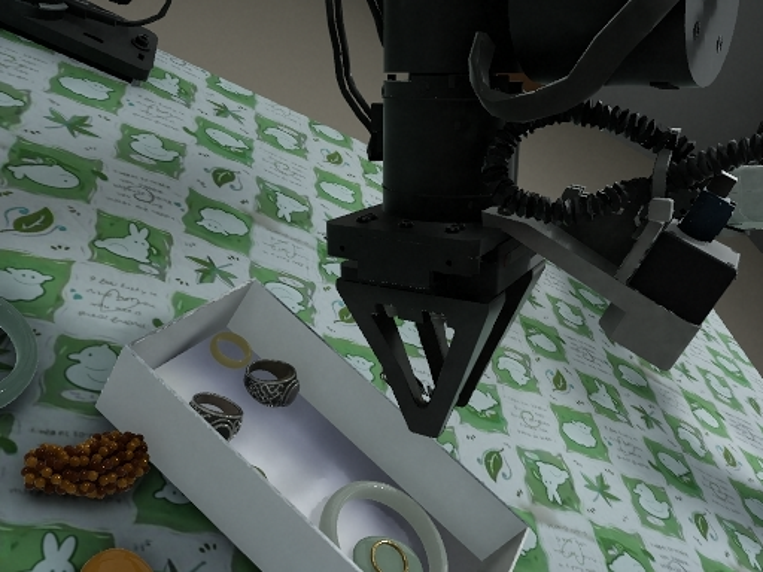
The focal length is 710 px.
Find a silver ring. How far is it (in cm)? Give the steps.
Pixel: (286, 382)
Opposite edges: (244, 375), (299, 390)
Size in pixels = √((299 − 244)² + (390 − 375)²) = 57 px
Actual size ≈ 3.0 cm
Distance from the camera = focal length × actual size ÷ size in pixels = 710 × 3.0 ÷ 57 = 37.4 cm
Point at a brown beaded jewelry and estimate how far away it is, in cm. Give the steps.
Pixel: (124, 456)
Opposite edges: (23, 480), (150, 455)
Size in pixels = √((150 − 23)² + (480 − 455)²) = 129 px
Actual size ≈ 5.1 cm
Distance from the camera = focal length × actual size ÷ size in pixels = 710 × 5.1 ÷ 129 = 28.1 cm
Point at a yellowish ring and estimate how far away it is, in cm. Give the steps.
Pixel: (218, 355)
Opposite edges: (216, 335), (245, 364)
Size in pixels = √((245 − 216)² + (364 − 335)²) = 41 px
Actual size ≈ 2.2 cm
Distance from the camera = focal length × actual size ÷ size in pixels = 710 × 2.2 ÷ 41 = 38.1 cm
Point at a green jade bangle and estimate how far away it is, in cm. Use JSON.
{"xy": [15, 382], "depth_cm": 29.2}
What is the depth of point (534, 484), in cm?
45.3
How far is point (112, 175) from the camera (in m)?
0.444
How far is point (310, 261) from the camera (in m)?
0.493
